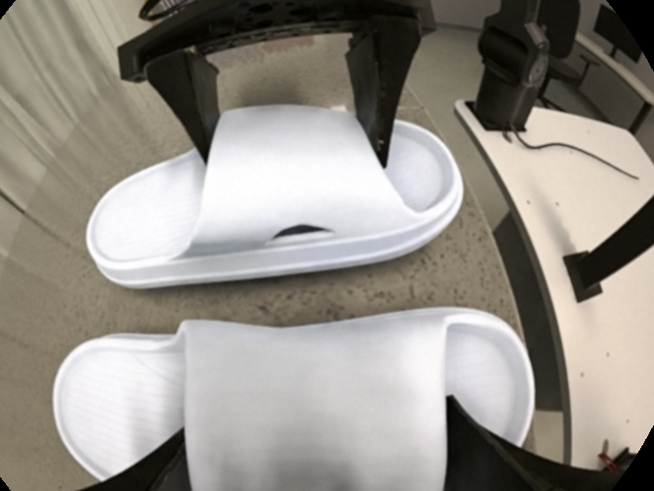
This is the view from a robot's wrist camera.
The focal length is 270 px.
What's the range from the camera to the spot at x=412, y=330?
76 mm
How far does the camera sit from the spot at x=348, y=31?
99 mm
Looking at this photo, is the spot at x=304, y=41 farther from the camera than the spot at x=236, y=241? True or false?
true
The pale blue slipper at x=252, y=207 and the spot at x=46, y=286: which one is nearer to the camera?
the pale blue slipper at x=252, y=207
Give me the range from the camera to the spot at x=213, y=116.
104 mm
Checking: how far is the spot at x=304, y=41 from the pale blue slipper at x=252, y=207?
377 mm
Measure the spot at x=412, y=330 to the spot at x=348, y=31, straight line.
131 mm
